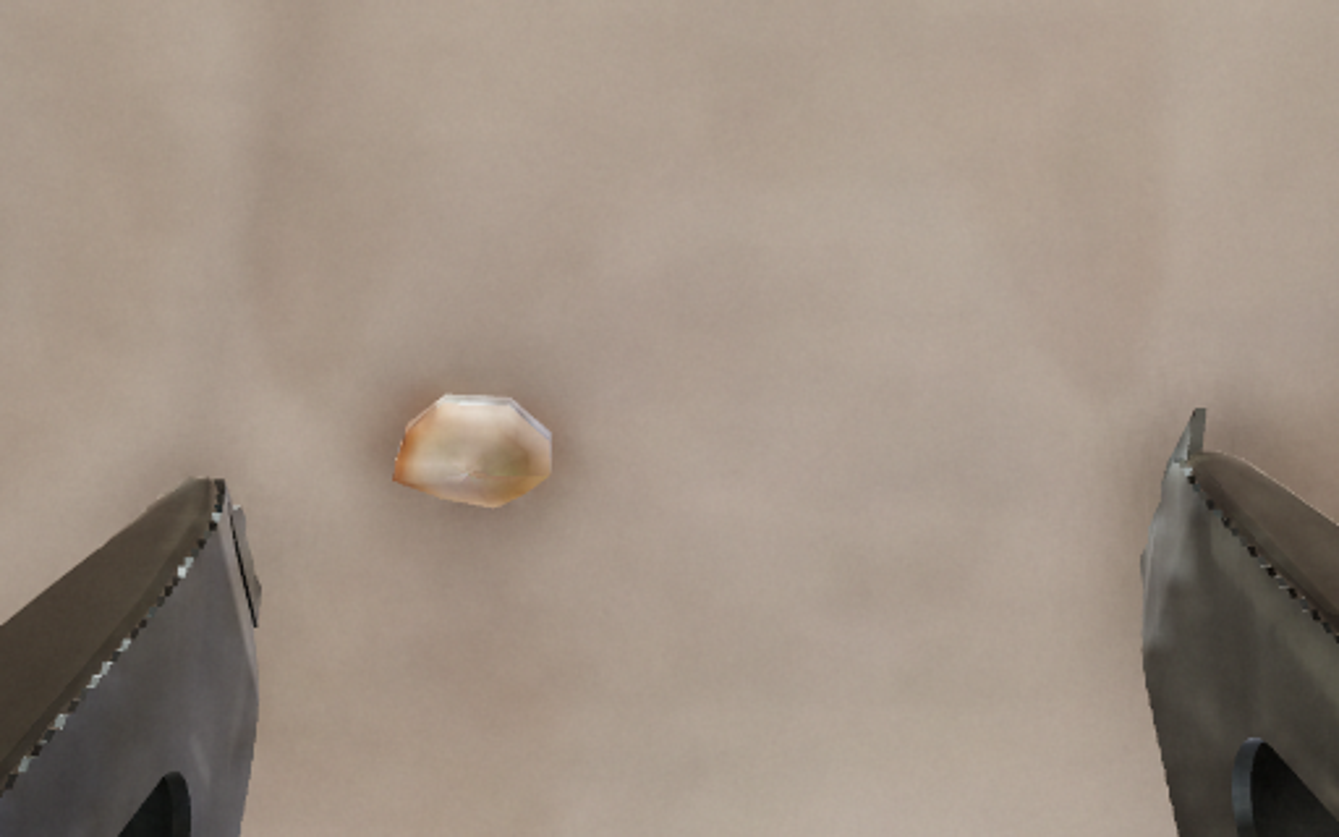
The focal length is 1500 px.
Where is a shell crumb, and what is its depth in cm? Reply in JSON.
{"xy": [448, 448], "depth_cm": 10.7}
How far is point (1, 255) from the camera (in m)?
0.100
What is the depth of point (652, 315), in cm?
10.3
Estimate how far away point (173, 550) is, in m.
0.087
